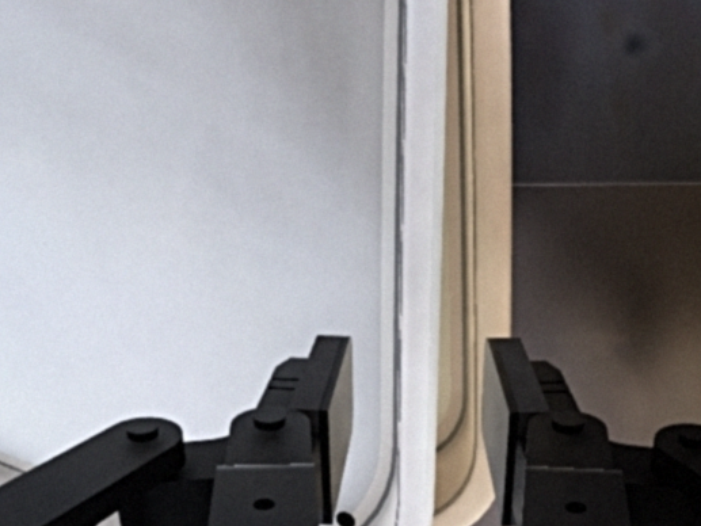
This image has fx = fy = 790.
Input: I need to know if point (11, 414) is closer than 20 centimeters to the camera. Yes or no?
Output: No
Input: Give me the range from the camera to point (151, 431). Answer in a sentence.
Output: The distance between the camera and point (151, 431) comes out to 11.0 centimeters.
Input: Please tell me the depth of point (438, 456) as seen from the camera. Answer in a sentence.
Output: Point (438, 456) lies at roughly 24.0 centimeters from the camera.
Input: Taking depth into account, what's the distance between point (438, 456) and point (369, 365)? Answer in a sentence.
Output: distance from point (438, 456) to point (369, 365) is roughly 4.6 centimeters
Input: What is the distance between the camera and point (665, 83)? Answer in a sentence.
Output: Point (665, 83) appears at a camera distance of 18.3 centimeters.
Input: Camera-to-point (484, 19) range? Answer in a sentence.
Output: Looking through the camera, point (484, 19) is about 17.0 centimeters away.
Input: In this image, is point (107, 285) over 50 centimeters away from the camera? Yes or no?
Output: No
